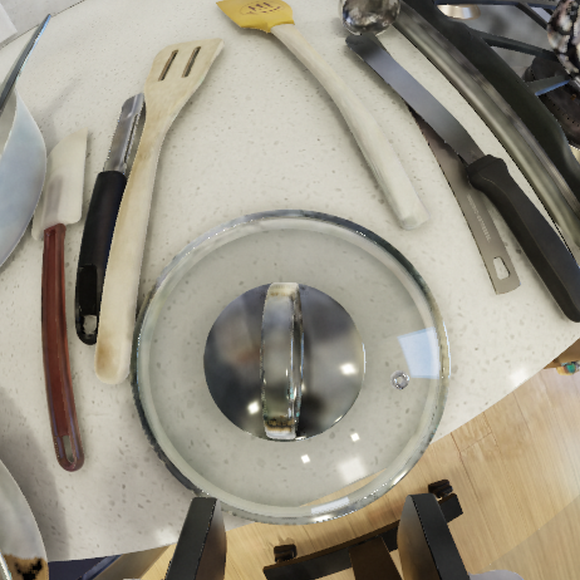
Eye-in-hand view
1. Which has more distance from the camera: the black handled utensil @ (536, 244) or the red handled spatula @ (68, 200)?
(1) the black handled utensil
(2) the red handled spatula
(2) the red handled spatula
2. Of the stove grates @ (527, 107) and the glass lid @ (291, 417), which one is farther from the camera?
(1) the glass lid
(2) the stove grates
(2) the stove grates
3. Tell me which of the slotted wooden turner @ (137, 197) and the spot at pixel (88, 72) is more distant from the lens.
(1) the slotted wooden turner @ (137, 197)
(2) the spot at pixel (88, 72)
(2) the spot at pixel (88, 72)
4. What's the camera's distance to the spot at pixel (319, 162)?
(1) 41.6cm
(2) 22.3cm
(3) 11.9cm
(2) 22.3cm
